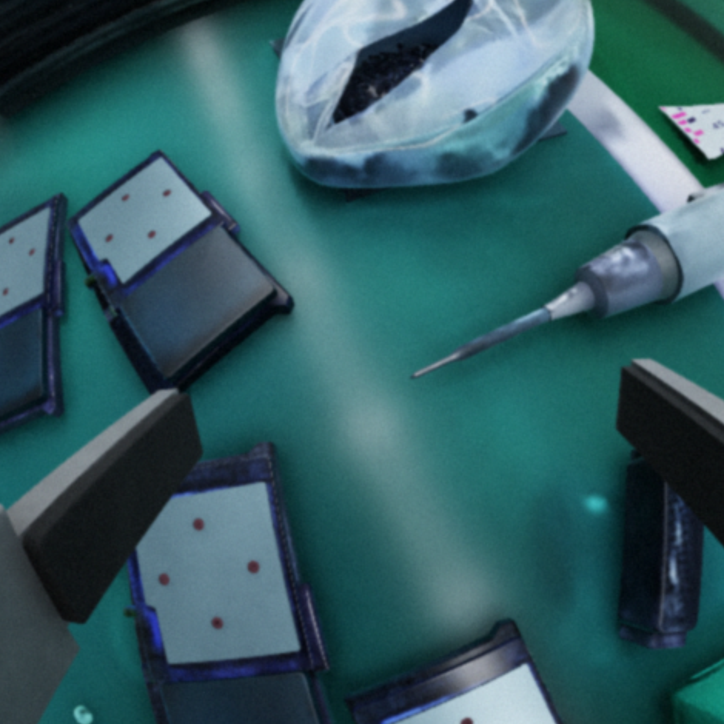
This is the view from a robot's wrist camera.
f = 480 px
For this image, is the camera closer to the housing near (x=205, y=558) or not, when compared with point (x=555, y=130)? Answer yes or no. Yes
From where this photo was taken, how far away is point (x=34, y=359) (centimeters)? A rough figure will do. Approximately 17 centimeters.
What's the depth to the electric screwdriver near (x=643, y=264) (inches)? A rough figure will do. Roughly 6 inches from the viewpoint.
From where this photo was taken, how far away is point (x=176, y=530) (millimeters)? 143 millimeters from the camera.
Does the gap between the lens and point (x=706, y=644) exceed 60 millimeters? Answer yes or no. Yes
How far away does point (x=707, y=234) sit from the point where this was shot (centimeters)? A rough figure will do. Its depth is about 15 centimeters.
